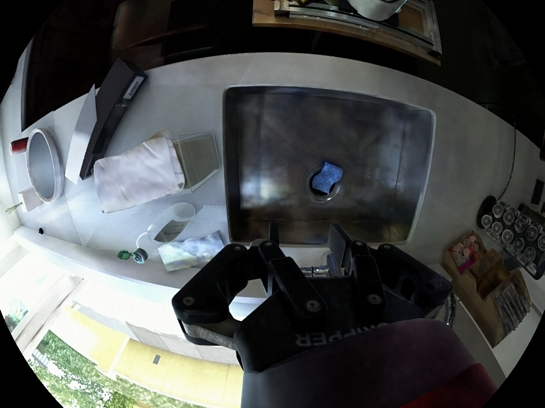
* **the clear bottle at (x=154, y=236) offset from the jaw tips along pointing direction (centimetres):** 16
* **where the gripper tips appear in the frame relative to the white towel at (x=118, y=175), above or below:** below
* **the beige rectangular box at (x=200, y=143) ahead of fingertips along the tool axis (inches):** 9
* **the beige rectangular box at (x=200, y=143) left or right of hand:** left
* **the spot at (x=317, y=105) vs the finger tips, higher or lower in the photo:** higher
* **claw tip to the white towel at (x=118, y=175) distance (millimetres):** 346
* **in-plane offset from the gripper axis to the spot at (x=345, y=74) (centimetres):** right by 14; up by 25
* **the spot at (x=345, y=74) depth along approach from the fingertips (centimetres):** 29
